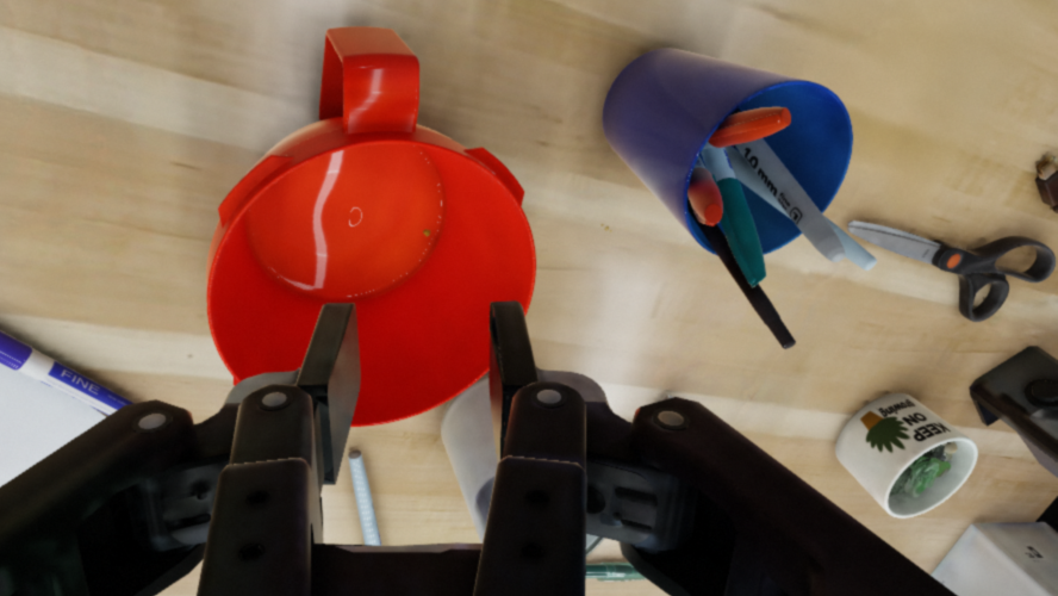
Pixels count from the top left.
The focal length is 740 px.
the white plant pot at column 939, row 460, width
Answer in metres. Answer: 0.096
How far away does the white plant pot at column 939, row 460 sit from the point where this was shot? Answer in metres. Answer: 0.558
